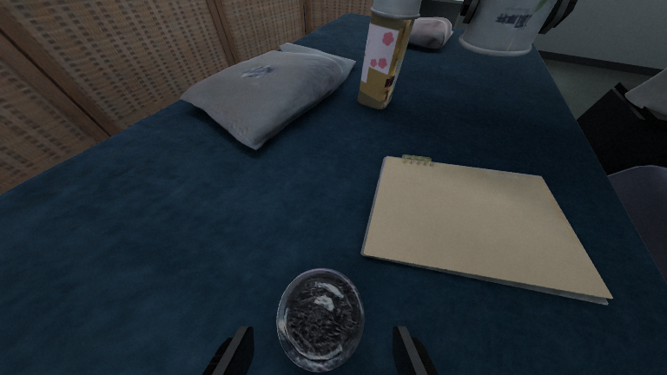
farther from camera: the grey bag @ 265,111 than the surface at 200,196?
Yep.
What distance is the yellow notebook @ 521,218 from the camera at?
Roughly 22.3 cm.
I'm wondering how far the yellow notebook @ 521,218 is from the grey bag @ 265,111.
Roughly 35.8 cm.
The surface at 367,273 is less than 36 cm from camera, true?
Yep.
